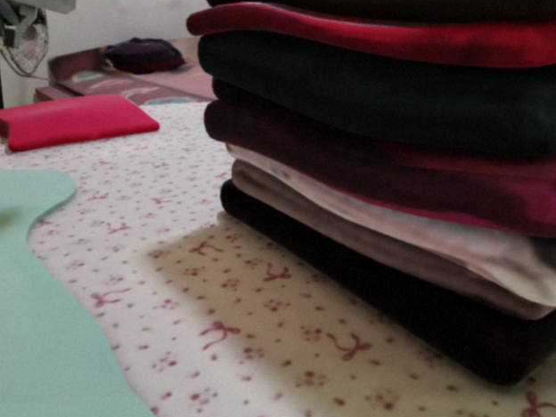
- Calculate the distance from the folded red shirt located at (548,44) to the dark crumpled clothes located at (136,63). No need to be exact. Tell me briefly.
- 188cm or so.
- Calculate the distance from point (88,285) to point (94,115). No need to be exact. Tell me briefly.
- 52cm or so.
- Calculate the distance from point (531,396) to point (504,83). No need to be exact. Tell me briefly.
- 18cm or so.
